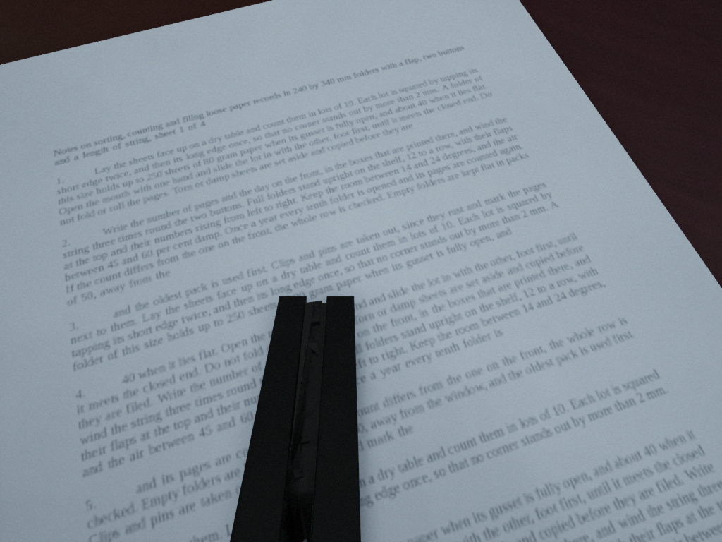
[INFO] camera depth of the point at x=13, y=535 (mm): 123
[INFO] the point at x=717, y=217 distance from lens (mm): 161
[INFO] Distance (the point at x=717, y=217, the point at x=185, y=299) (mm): 167
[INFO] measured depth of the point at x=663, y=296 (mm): 148
